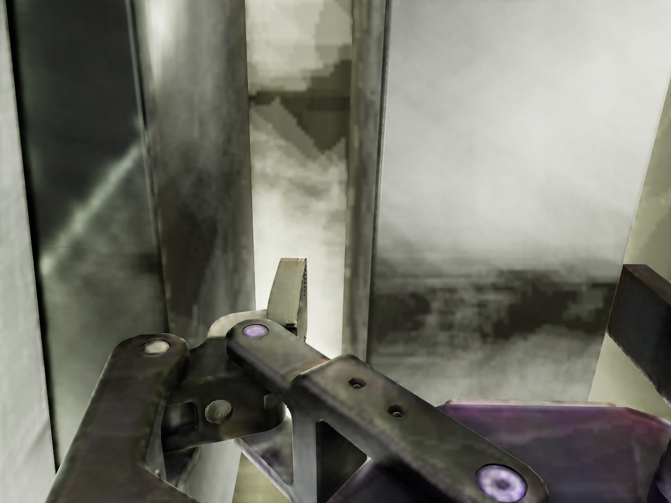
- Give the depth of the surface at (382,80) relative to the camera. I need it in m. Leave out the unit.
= 0.121
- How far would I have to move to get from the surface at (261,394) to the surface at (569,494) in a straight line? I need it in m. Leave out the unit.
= 0.058
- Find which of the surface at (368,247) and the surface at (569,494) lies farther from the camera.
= surface at (368,247)
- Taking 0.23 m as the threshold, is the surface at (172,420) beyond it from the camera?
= No.
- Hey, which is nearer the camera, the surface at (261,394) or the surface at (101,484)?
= surface at (101,484)
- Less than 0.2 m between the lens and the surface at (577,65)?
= Yes.
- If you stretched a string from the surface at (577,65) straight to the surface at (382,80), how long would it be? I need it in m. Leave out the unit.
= 0.041
